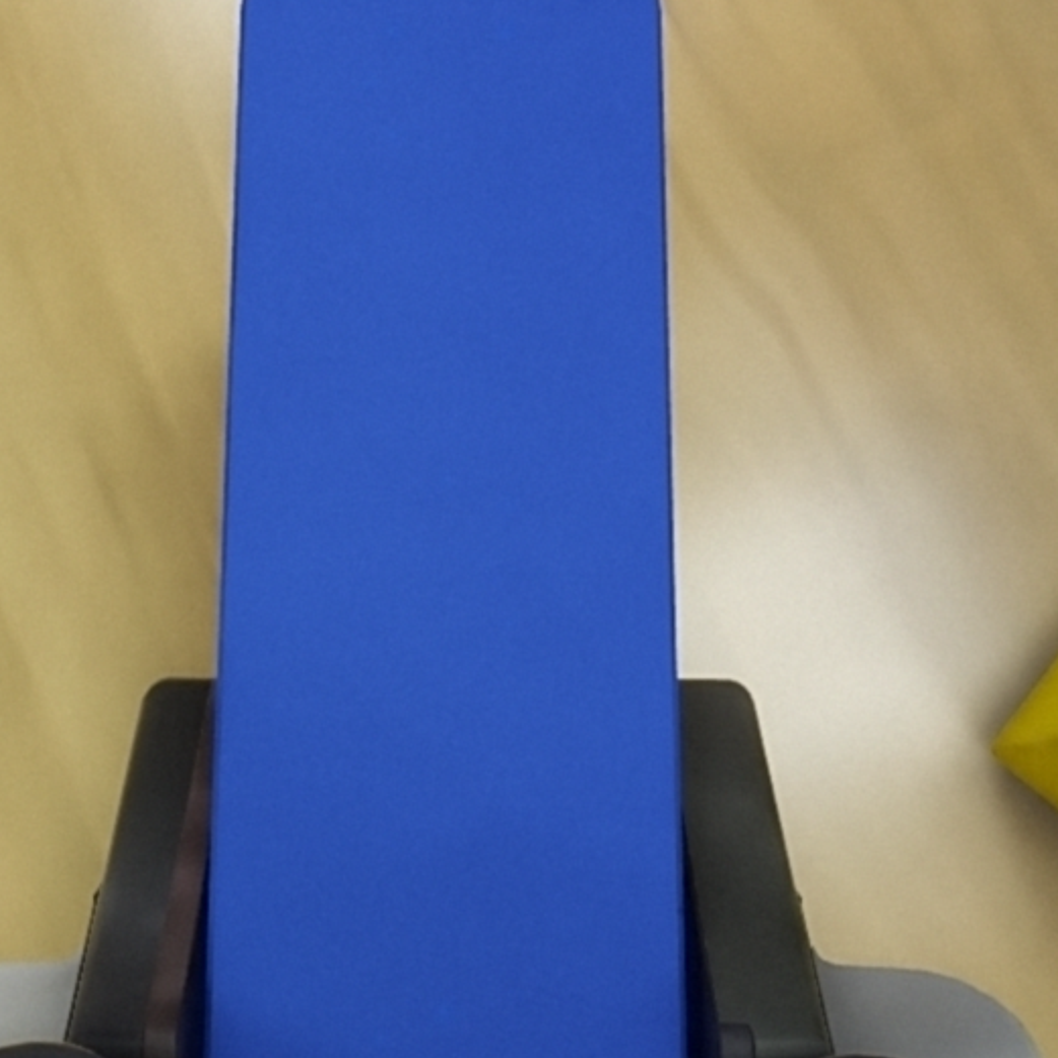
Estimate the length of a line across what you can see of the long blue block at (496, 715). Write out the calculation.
True size ≈ 2.8 cm
Endpoints: (215, 715), (677, 715)
Size in the image = 677 - 215 = 462 px
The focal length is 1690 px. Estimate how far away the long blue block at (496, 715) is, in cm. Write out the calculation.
Distance = focal length * true size / size in the image = 1690 * 2.8 / 462 = 10.2 cm
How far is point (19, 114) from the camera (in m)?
0.206
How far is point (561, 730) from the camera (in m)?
0.101
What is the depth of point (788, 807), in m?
0.190
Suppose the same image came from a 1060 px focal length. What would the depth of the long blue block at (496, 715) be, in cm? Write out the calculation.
Distance = focal length * true size / size in the image = 1060 * 2.8 / 462 = 6.4 cm
